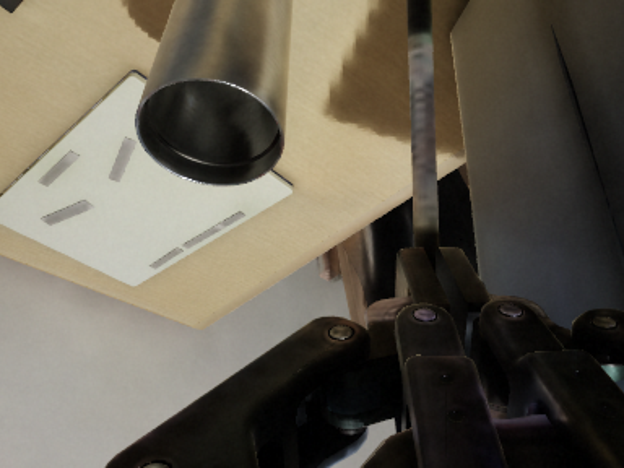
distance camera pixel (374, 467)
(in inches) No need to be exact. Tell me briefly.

About 3 inches.

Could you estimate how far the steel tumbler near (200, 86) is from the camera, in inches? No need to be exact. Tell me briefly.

Roughly 15 inches.

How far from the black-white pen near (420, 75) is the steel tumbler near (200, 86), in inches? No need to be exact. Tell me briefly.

I get 9 inches.

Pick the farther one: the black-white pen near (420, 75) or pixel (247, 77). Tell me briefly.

Pixel (247, 77) sits farther back.

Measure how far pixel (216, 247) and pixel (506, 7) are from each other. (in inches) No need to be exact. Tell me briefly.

About 18 inches.

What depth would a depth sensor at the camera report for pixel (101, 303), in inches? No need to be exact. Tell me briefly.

33 inches, roughly.

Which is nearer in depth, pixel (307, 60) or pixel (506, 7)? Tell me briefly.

That's pixel (506, 7).

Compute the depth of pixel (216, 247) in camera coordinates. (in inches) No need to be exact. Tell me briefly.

The camera is 29 inches from pixel (216, 247).

